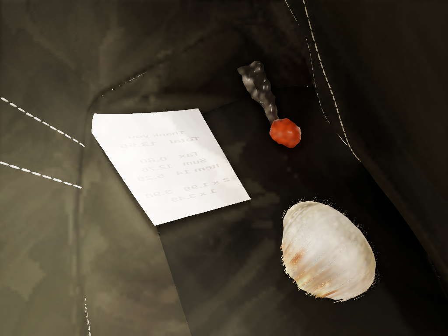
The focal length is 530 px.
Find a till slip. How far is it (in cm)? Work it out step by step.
Pixel: (184, 178)
Edge pixels: (125, 183), (212, 133)
Size in pixels = √((212 − 125)² + (183 − 133)²) = 100 px
Actual size ≈ 6.1 cm
Depth = focal length × actual size ÷ size in pixels = 530 × 6.1 ÷ 100 = 32.3 cm
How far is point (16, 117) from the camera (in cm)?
24.7
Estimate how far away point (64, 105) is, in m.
0.275
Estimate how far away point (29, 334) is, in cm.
23.7
